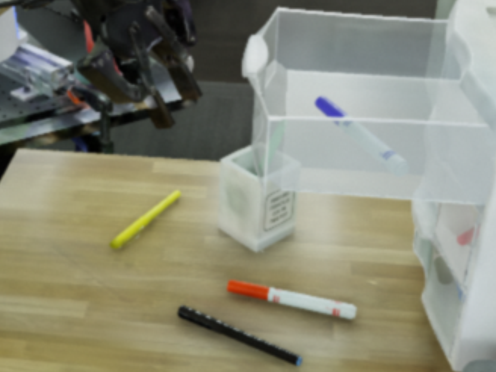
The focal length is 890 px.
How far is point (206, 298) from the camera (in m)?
0.956
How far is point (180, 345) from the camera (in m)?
0.893
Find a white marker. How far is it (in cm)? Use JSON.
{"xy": [331, 309], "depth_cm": 92.5}
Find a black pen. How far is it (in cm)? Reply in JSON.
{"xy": [275, 351], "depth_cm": 87.2}
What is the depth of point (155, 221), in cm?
108.2
